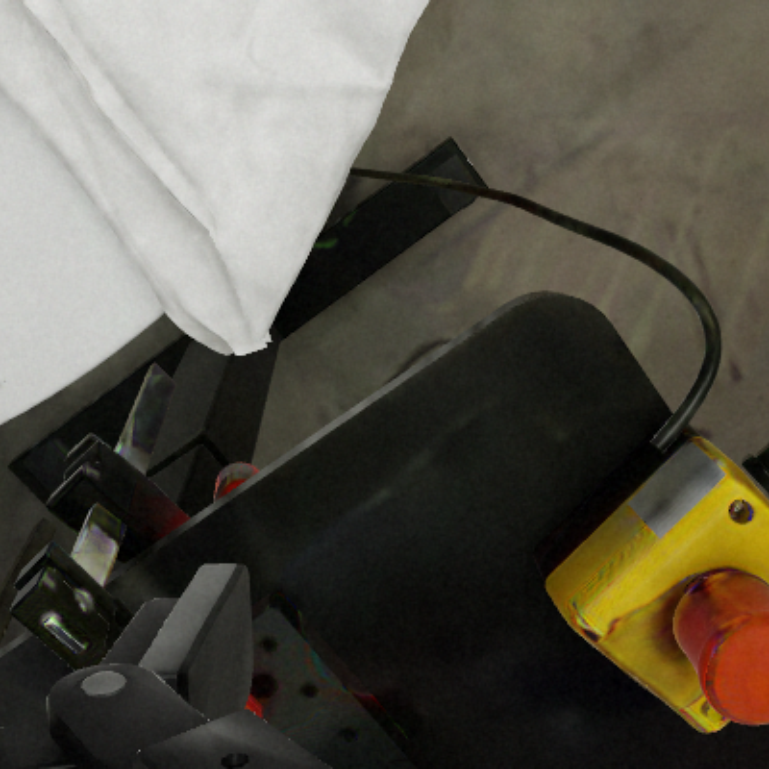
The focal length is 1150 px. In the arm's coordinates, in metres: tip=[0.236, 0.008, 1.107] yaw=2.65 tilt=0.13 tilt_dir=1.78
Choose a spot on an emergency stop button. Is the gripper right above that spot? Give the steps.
Emergency stop button: at (656, 564)
Going straight down, the gripper lands at: (389, 76)
Gap right in the picture ≈ 0.069 m
Gap up in the picture ≈ -0.093 m
Picture right, in the arm's axes = (cos(yaw), sin(yaw)) = (cos(2.65), sin(2.65)) = (-0.882, 0.472)
Picture up, in the arm's axes = (-sin(yaw), cos(yaw)) = (-0.472, -0.882)
Move = gap right × picture right + gap up × picture up = 0.069 × (-0.882, 0.472) + (-0.093) × (-0.472, -0.882) = (-0.017, 0.115) m
New position = tip + move = (0.236, 0.008) + (-0.017, 0.115) = (0.219, 0.123) m
Distance to move = √((-0.017)² + 0.115²) = 0.116 m
Lined up (within 0.02 m)? 0.116 ≥ 0.02, so no
